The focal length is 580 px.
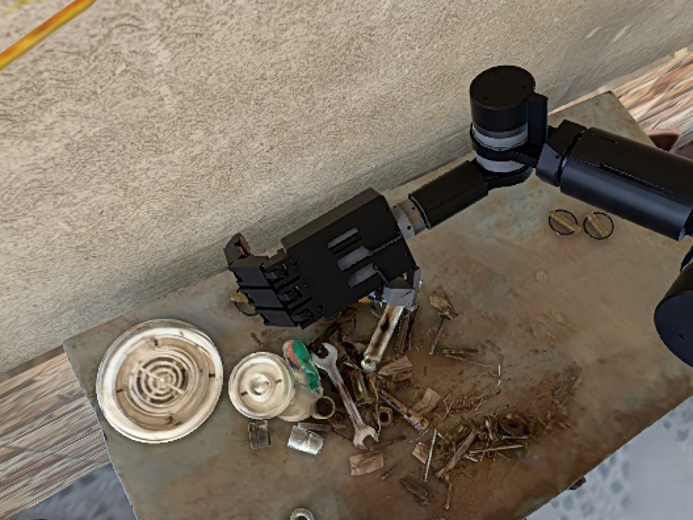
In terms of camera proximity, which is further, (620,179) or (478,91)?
(478,91)

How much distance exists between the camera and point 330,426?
805 millimetres

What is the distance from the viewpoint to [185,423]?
77.5 cm

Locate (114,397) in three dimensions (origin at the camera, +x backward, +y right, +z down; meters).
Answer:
(-0.781, -0.312, 0.184)

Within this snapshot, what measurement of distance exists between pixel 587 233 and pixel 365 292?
1.533 ft

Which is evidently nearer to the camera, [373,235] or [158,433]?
[373,235]

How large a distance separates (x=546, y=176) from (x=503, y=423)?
1.244 feet

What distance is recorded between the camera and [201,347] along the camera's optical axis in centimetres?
81.4

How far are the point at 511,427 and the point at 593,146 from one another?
1.396 feet

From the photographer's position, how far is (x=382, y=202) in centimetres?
67.7

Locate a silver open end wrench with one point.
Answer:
(360, 431)

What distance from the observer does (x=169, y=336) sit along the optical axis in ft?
2.689

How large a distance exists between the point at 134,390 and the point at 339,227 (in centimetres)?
37.0

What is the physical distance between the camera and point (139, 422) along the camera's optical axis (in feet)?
2.540

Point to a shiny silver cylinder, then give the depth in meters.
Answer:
(299, 439), 0.773 meters

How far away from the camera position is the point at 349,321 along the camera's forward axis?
864mm

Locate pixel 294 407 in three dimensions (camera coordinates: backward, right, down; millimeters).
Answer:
(-811, -72, 205)

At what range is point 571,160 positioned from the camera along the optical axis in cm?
60.5

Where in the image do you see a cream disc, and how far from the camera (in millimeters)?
(263, 382), 806 millimeters

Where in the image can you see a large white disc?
(166, 391)

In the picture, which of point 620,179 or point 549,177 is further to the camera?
point 549,177
